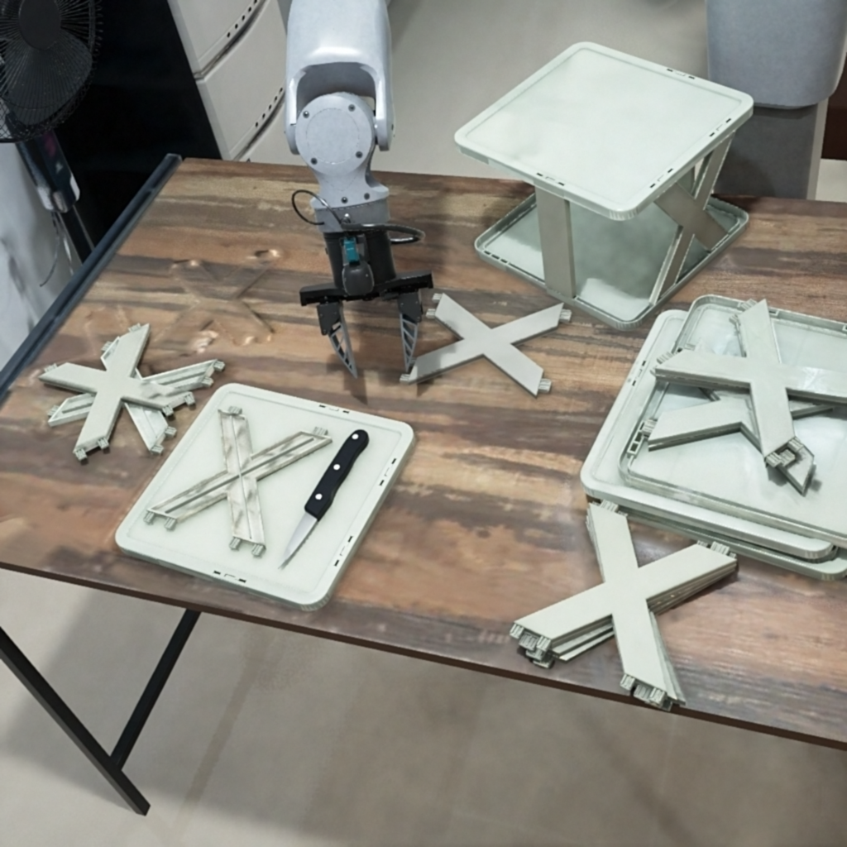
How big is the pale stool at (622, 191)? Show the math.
Physical size ≈ 37.8 cm
Opposite edges: (454, 135), (744, 232)
Apparent size = √((744 − 454)² + (232 − 135)²) = 306 px
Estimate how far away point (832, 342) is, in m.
1.154
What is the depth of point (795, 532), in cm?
101.7
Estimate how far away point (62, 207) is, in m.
2.038
